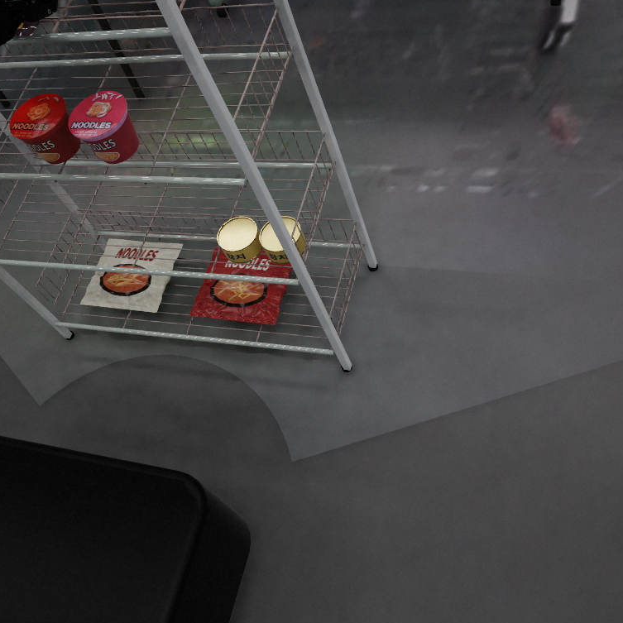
1. Pick the nearer of the gold tin at <246, 236> and the red container at <44, 115>.
The red container is nearer the lens.
2. How far does the camera sit from the surface at <529, 530>? No need to be exact.
I'd say 1.3 meters.
3. Where along the depth axis is the surface at <568, 78>, counting from the camera? No need to be exact.
Roughly 1.8 meters from the viewpoint.
4. camera to the surface at <502, 323> distance pls
No need to be exact.
The surface at <502, 323> sits about 1.5 meters away.
5. I wonder if the surface at <402, 566> is further away from the camera than the surface at <7, 342>. True or false?
False
